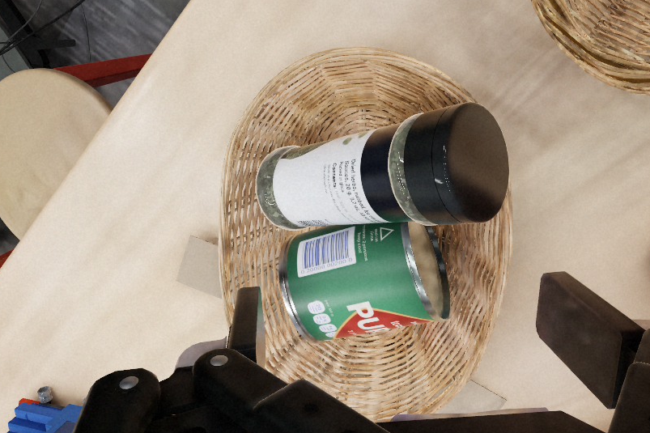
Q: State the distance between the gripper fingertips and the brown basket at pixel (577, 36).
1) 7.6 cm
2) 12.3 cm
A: 2
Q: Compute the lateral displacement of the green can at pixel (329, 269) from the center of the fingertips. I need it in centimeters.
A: 1.3 cm to the left
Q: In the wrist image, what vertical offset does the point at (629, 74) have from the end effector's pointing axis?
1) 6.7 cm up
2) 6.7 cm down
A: 1
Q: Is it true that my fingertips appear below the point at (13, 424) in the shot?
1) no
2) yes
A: 1
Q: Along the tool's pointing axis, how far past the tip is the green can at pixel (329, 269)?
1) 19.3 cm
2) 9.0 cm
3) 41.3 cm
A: 2
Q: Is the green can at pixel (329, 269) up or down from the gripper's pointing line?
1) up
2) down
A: 2
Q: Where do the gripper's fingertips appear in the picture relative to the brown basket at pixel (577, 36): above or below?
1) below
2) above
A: 1
